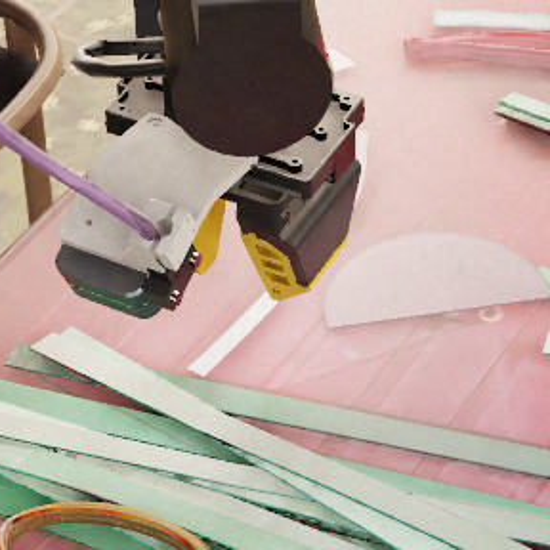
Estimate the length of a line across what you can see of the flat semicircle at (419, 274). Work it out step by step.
Physical size ~ 9.1 cm
Edges: (328, 287), (527, 259)
Apparent size = sqrt((527 - 328)**2 + (287 - 259)**2) = 201 px
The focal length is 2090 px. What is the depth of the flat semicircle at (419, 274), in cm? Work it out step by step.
Distance from the camera = focal length * physical size / apparent size = 2090 * 9.1 / 201 = 94.6 cm
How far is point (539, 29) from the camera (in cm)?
107.9
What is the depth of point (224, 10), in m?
0.707
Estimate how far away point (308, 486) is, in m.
0.840
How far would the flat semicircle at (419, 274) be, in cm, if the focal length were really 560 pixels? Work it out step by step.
Distance from the camera = focal length * physical size / apparent size = 560 * 9.1 / 201 = 25.4 cm
